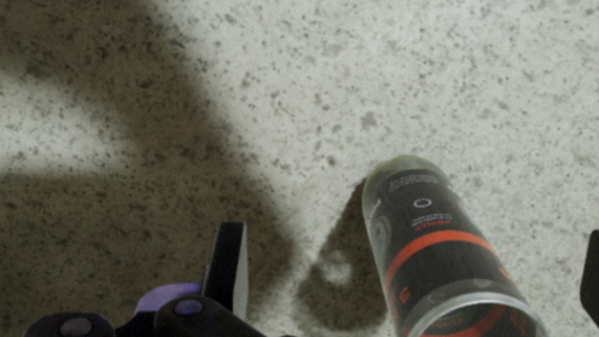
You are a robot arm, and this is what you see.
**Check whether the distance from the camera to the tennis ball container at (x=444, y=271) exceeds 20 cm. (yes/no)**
yes

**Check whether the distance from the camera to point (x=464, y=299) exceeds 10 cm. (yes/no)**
yes

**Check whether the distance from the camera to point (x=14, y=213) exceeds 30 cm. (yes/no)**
yes

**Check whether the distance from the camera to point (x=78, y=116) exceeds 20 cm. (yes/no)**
yes

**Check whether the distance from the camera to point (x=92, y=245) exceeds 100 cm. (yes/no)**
no

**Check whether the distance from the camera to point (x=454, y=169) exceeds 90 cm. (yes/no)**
no

